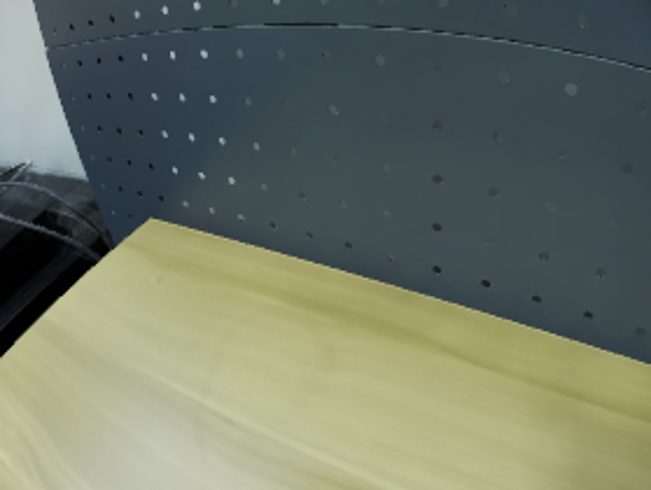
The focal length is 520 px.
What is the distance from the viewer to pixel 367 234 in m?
0.256

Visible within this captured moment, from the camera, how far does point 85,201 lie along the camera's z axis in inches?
27.09

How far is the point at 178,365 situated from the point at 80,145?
22.1 cm

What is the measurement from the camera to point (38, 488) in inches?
7.71

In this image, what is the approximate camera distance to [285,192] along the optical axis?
0.894 feet

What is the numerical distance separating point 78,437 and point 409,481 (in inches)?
6.16

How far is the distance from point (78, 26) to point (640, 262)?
1.121 feet

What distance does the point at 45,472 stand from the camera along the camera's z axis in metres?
0.203

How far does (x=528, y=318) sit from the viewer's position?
0.744 ft

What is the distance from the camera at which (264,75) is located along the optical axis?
23.5cm

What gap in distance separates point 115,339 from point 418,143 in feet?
0.610

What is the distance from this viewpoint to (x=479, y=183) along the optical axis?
203 mm

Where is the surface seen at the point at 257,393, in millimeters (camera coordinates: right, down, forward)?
(-31, 64, 221)

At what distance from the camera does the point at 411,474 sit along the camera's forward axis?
0.177m

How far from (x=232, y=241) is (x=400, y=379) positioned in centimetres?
15.0

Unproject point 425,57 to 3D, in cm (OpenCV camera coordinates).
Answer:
(3.5, -7.2, 18.6)

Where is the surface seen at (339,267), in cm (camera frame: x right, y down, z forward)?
(0.8, 1.2, 28.2)
